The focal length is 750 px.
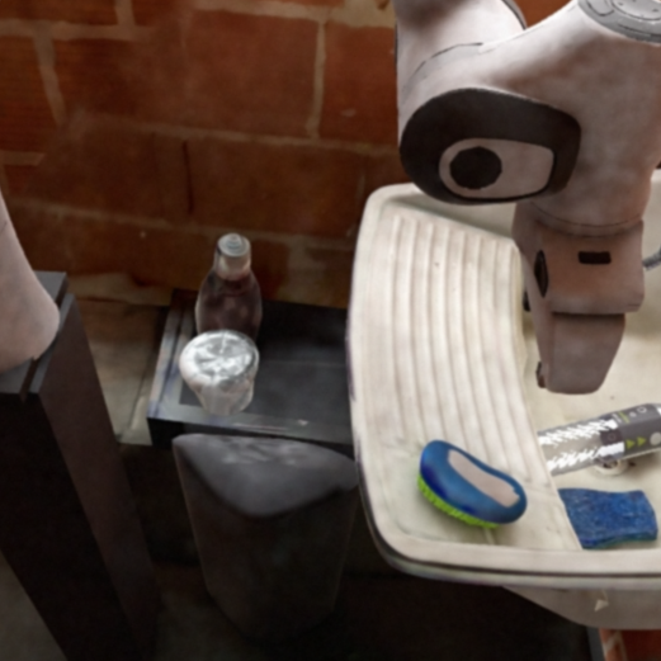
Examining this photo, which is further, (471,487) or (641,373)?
(641,373)

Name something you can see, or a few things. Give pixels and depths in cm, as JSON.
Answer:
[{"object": "blue scrub brush", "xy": [459, 489], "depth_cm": 67.7}, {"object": "dark reddish-brown bottle", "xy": [220, 296], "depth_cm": 107.0}, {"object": "clear detergent bottle", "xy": [588, 434], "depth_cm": 95.6}]

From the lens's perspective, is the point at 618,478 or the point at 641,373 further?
the point at 641,373

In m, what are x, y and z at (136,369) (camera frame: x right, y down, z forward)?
(-0.333, 0.068, 1.270)

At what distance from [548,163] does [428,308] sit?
421 mm

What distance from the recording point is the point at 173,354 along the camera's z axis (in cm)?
118.2

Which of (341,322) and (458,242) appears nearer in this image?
(458,242)

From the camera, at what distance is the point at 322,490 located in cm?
104.5

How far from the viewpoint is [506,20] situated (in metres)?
0.522

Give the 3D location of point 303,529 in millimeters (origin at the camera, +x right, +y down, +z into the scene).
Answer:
(-38, 287, 1071)

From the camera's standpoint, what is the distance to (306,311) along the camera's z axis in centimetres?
125.8

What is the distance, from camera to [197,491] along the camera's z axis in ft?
3.587

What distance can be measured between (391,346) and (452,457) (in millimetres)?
169

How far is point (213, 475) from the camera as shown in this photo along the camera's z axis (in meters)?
1.049

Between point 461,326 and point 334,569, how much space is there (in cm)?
56.8

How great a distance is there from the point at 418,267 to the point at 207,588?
0.844 meters

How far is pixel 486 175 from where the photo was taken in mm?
479

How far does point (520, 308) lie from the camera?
3.569 feet
